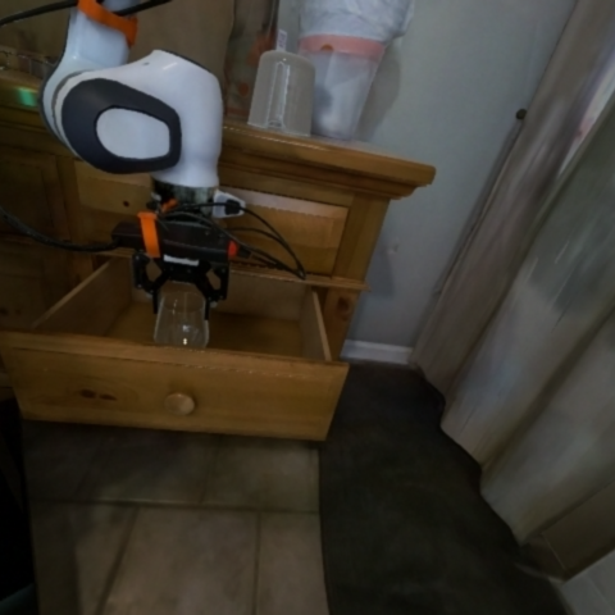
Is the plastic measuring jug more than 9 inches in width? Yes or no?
no
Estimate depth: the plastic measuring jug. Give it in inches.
It's 22.4 inches away.
